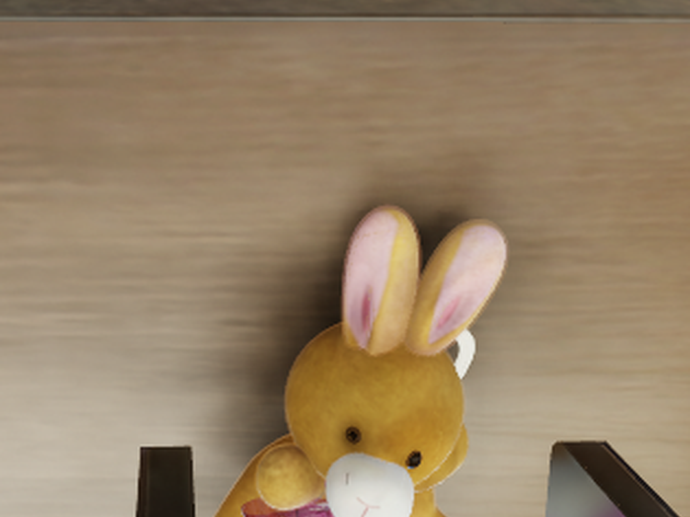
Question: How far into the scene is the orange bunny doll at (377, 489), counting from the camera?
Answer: 8.0in

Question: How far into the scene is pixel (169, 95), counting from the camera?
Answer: 7.6in

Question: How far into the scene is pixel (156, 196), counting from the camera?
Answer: 8.0in

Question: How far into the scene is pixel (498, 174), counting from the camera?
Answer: 8.3in

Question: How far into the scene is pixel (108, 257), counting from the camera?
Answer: 8.3in

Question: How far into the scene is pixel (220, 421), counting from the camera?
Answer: 9.4in

